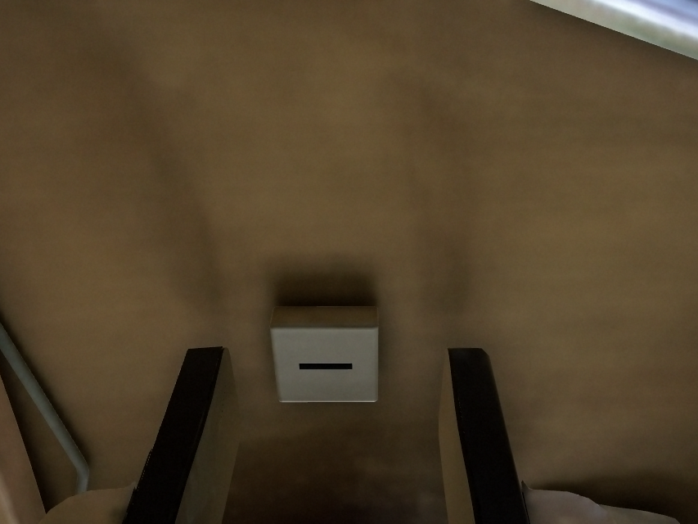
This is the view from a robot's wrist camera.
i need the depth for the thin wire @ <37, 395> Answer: The camera is 12.4 cm from the thin wire @ <37, 395>.
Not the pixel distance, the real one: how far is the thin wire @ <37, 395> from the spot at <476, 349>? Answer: 8.6 cm or so.
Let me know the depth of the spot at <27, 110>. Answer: Around 9.6 cm.
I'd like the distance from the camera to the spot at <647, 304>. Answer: It's 11.2 cm away.
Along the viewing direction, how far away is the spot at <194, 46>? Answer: That's 8.9 cm.
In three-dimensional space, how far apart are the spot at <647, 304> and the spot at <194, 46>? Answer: 8.8 cm or so.
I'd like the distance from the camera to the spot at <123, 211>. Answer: That's 10.5 cm.
